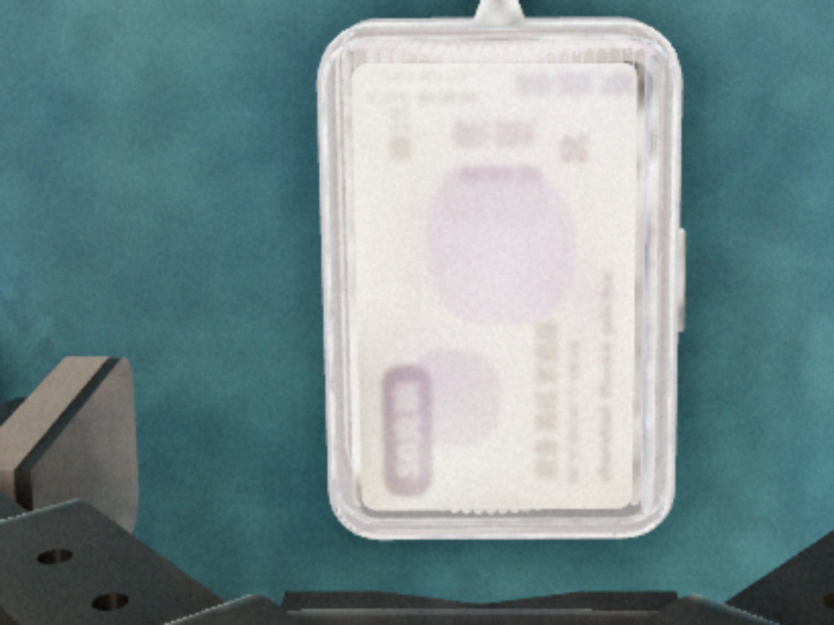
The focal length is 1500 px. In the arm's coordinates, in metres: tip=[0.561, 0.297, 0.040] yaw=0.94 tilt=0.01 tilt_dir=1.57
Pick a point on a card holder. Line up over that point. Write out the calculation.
Card holder: at (519, 286)
Spot straight below the gripper: (496, 283)
Error right in the image: about 0.004 m
Error up in the image: about 0.000 m
Image right, in the arm's axes = (cos(yaw), sin(yaw)) = (cos(0.94), sin(0.94)) = (0.590, 0.808)
Image up, in the arm's axes = (-sin(yaw), cos(yaw)) = (-0.808, 0.590)
Move = error right * image right + error up * image up = 0.004 * (0.590, 0.808) + 0.000 * (-0.808, 0.590) = (0.002, 0.003) m
Target = tip + move = (0.561, 0.297) + (0.002, 0.003) = (0.563, 0.300) m
Length of the move = sqrt(0.002^2 + 0.003^2) = 0.004 m
Lined up already (within 0.02 m)? 0.004 < 0.02, so yes
